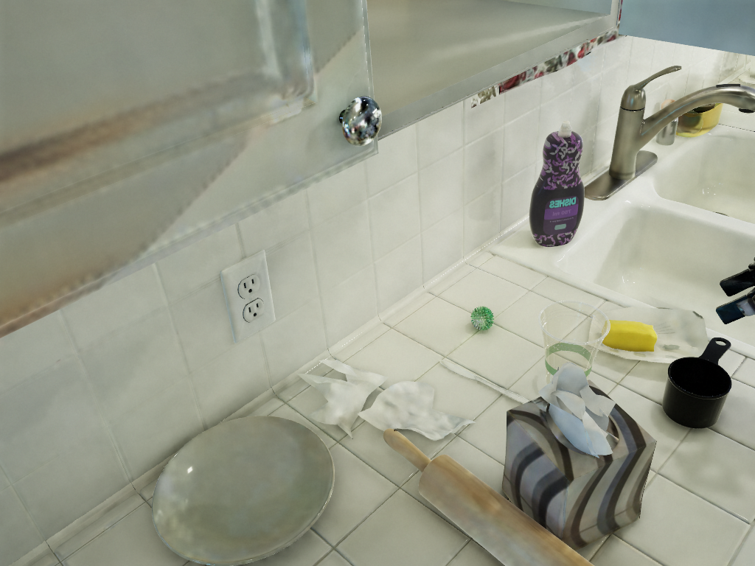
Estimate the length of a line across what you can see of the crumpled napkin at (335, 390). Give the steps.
Actual span ≈ 10.1 cm
Opposite edges: (300, 373), (363, 404)
Span in pixels = √((363 - 300)² + (404 - 373)²) = 70 px
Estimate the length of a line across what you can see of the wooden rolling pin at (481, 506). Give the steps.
Actual span ≈ 5.6 cm
Opposite edges: (464, 531), (494, 490)
Span in pixels = √((494 - 464)² + (531 - 490)²) = 51 px
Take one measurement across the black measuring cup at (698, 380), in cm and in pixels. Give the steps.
Actual span ≈ 11.0 cm
Opposite edges: (690, 428), (704, 349)
Span in pixels = √((704 - 690)² + (428 - 349)²) = 80 px
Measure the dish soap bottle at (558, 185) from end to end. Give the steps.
Actual span ≈ 23.5 cm
Opposite edges: (551, 246), (567, 121)
Span in pixels = √((567 - 551)² + (246 - 121)²) = 126 px
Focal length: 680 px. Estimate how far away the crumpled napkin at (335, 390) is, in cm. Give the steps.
Depth = focal length × actual span / span in pixels = 680 × 10.1 / 70 = 98.1 cm
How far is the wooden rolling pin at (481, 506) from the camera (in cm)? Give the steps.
Depth = focal length × actual span / span in pixels = 680 × 5.6 / 51 = 74.7 cm
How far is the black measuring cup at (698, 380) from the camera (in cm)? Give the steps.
Depth = focal length × actual span / span in pixels = 680 × 11.0 / 80 = 93.5 cm
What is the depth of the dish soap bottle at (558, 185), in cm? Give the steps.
Depth = focal length × actual span / span in pixels = 680 × 23.5 / 126 = 126.8 cm
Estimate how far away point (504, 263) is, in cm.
123.0
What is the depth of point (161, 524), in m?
0.78
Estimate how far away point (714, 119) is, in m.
1.62
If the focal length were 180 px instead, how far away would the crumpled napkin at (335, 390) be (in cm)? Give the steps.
Depth = focal length × actual span / span in pixels = 180 × 10.1 / 70 = 26.0 cm
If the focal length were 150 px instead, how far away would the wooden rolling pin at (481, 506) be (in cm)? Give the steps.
Depth = focal length × actual span / span in pixels = 150 × 5.6 / 51 = 16.5 cm
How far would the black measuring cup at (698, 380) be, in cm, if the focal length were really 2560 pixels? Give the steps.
Depth = focal length × actual span / span in pixels = 2560 × 11.0 / 80 = 352.0 cm
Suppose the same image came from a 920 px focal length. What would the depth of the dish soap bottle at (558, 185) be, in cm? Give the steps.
Depth = focal length × actual span / span in pixels = 920 × 23.5 / 126 = 171.6 cm
